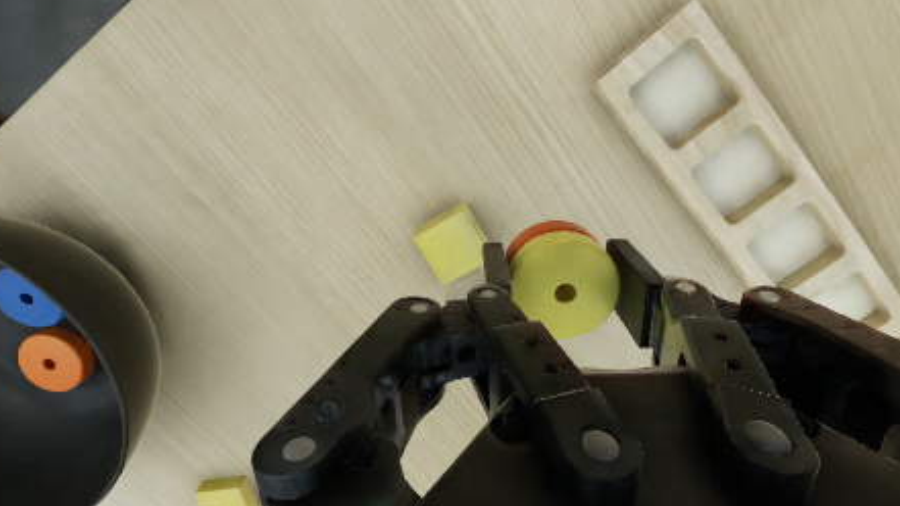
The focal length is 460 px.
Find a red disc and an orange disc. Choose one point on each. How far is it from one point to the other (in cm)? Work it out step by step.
Red disc: pixel (556, 227), depth ≈ 15.5 cm
Orange disc: pixel (72, 356), depth ≈ 26.1 cm
Offset across the image ≈ 26.1 cm
Depth offset = 26.1 − 15.5 = 10.6 cm
Total distance = √(offset across the image² + depth offset²) = √(26.1² + 10.6²) = 28.2 cm
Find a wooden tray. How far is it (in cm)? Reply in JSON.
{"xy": [739, 184], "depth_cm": 23.5}
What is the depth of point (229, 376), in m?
0.282
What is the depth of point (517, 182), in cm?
24.1
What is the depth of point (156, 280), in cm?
26.2
